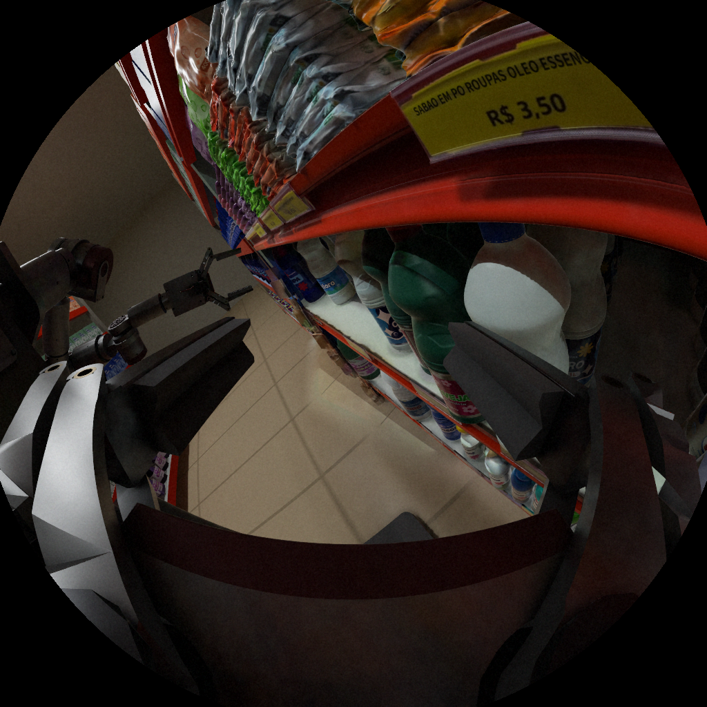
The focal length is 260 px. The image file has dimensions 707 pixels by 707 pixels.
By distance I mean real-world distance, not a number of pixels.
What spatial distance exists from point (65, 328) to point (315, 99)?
68.9 cm

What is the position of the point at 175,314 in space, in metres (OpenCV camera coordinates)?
(-0.397, -0.087, 0.479)

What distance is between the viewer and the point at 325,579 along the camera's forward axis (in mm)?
14

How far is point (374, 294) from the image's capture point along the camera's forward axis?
384 millimetres

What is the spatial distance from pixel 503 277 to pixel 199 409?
0.483ft

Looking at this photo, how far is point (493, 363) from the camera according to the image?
66mm

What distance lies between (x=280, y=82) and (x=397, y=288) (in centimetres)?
17.9

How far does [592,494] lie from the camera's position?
1.5cm

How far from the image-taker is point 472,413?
10.95 inches

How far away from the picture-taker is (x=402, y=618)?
0.43 inches

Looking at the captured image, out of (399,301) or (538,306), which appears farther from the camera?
(399,301)

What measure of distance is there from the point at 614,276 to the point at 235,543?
1.724 ft

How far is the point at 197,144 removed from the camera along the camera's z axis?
1.097 feet

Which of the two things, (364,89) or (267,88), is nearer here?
(364,89)

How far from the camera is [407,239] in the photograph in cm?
17.8

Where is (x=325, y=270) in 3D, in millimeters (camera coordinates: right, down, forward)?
(-75, -224, 671)
